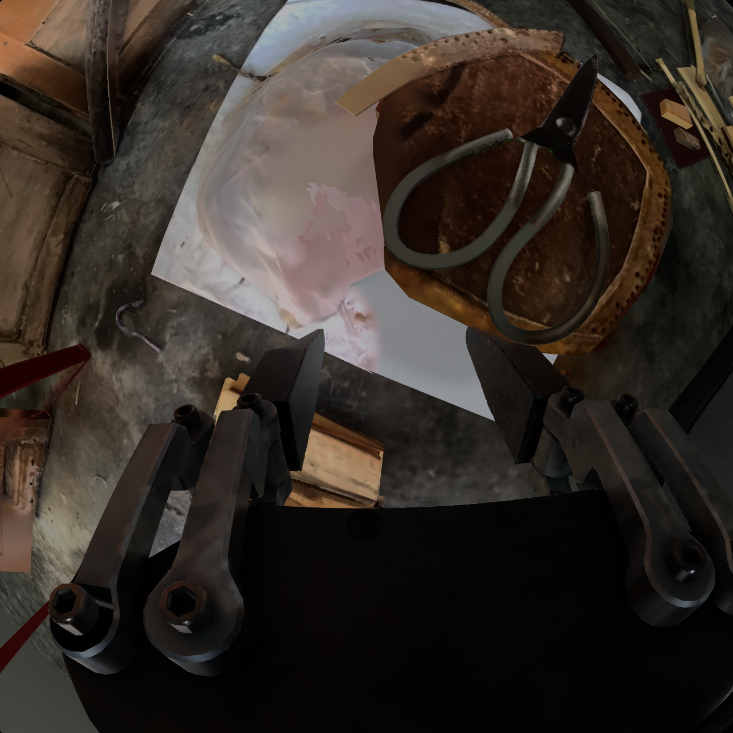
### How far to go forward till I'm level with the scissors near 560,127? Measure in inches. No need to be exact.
approx. 2 in

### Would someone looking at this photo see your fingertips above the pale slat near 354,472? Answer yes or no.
yes

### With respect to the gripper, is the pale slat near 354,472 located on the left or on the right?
left

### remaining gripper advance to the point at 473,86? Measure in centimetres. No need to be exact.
approx. 8 cm

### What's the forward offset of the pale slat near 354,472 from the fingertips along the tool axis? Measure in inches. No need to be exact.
approx. 5 in

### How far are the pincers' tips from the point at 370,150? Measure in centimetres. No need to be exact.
approx. 17 cm

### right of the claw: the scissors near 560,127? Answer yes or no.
yes

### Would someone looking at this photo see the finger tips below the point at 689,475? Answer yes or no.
no

